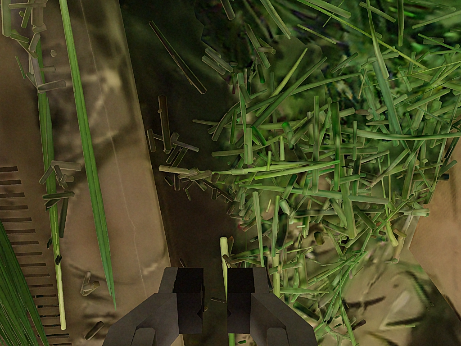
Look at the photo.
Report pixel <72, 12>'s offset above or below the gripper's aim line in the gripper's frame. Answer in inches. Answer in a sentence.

In the gripper's own frame, the vertical correction needed to align with pixel <72, 12> is 4.0 inches up.

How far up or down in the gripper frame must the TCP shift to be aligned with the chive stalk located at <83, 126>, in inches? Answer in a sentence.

The gripper's vertical error to the chive stalk located at <83, 126>, expressed in its own frame, is 1.0 inches up.

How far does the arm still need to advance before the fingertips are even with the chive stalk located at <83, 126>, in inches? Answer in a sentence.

Looking down the gripper's axis, the fingertips are behind the chive stalk located at <83, 126> by 5.7 inches.

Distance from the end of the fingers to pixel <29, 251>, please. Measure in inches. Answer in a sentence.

The separation between the fingertips and pixel <29, 251> measures 9.2 inches.

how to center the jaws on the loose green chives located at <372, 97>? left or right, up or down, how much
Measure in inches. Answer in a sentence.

The horizontal and vertical correction to target the loose green chives located at <372, 97> is 4.7 inches right and 1.6 inches up.

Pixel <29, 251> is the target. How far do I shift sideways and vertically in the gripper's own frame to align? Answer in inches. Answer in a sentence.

In the tool frame, pointing the fingers straight at pixel <29, 251> calls for a shift of 6.4 inches left and 3.2 inches down.

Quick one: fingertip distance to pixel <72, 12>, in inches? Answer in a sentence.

The distance from the fingertips to pixel <72, 12> is 8.2 inches.

